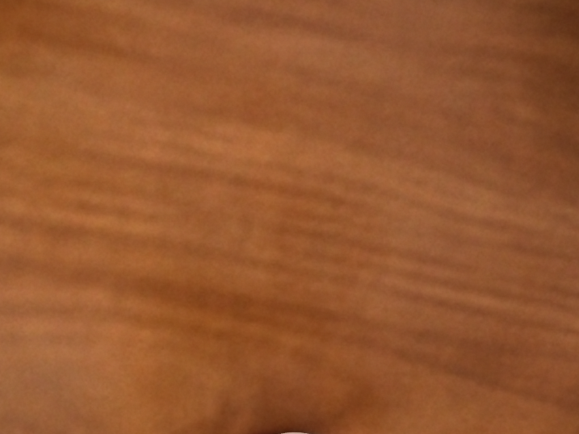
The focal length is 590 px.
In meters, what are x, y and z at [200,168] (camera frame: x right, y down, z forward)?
(-0.023, -0.013, 0.153)

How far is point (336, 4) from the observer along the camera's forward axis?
15.5cm

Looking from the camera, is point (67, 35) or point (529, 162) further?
point (529, 162)

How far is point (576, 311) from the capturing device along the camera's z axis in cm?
18.1

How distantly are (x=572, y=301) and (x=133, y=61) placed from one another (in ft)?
0.47

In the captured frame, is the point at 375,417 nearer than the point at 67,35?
No

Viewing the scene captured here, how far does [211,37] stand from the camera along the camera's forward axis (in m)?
0.15

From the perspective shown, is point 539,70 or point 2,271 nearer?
point 2,271

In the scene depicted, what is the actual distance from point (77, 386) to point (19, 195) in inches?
1.98

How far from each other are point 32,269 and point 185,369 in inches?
1.83

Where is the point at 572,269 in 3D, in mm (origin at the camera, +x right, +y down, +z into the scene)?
(86, 16, 179)

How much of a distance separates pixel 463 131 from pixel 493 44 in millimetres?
25

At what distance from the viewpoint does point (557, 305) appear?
0.588ft

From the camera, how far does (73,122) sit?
145 mm

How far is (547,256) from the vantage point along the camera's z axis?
17.7 centimetres

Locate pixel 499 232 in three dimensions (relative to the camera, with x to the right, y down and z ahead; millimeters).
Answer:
(61, 5, 172)

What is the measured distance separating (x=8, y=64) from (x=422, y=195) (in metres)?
0.11

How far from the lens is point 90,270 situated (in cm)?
15.0

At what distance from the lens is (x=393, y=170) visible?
0.536ft

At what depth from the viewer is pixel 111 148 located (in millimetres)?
148

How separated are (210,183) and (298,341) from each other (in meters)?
0.05
